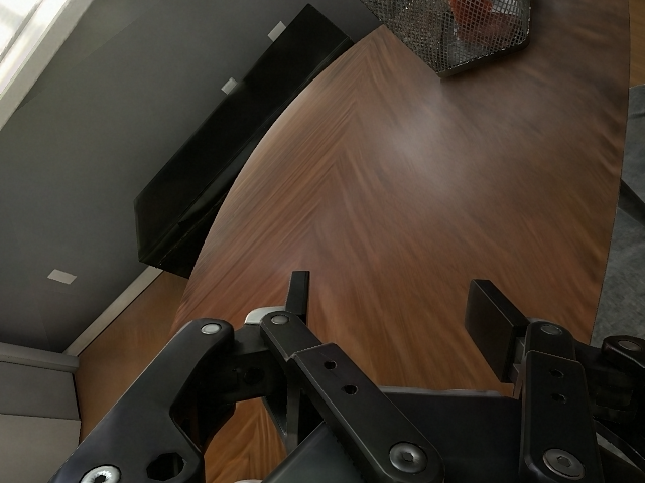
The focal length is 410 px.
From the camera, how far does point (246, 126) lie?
62.63 inches

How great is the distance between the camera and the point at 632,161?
0.681 metres

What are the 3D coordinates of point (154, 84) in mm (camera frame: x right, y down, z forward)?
(-704, -662, 1713)

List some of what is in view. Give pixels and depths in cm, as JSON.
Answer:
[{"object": "mesh container", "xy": [468, 60], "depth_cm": 29.9}]

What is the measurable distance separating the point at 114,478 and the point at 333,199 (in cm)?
30.0

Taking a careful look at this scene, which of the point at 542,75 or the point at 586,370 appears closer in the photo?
the point at 586,370

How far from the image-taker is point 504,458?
0.075m

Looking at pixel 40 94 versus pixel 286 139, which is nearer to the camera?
pixel 286 139

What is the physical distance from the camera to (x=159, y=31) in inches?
62.71

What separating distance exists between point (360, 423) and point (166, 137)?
79.43 inches

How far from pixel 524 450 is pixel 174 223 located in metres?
1.730

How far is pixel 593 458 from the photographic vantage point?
68 mm

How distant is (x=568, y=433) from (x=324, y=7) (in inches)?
77.81

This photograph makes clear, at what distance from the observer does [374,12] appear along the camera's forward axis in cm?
26.9

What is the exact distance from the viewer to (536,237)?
22.7 centimetres

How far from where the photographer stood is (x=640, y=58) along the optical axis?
123.6 cm

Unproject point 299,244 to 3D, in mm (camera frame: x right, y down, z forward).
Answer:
(-20, 2, 358)
